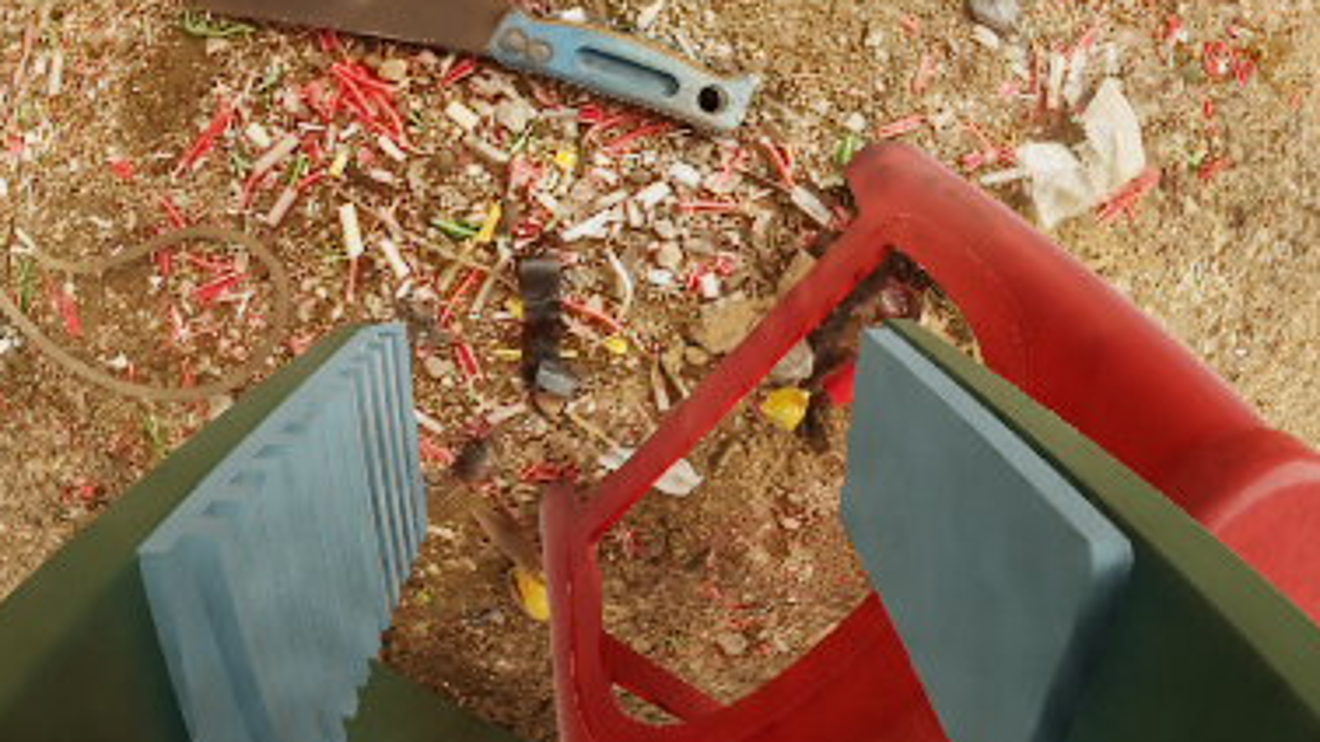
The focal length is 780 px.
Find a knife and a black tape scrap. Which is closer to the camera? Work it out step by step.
Knife: pixel (456, 15), depth ≈ 27.7 cm
Black tape scrap: pixel (537, 369), depth ≈ 35.3 cm
Comparison: 27.7 < 35.3
Answer: knife
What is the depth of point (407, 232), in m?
0.328
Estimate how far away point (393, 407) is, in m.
0.074
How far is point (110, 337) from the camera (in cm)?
34.8
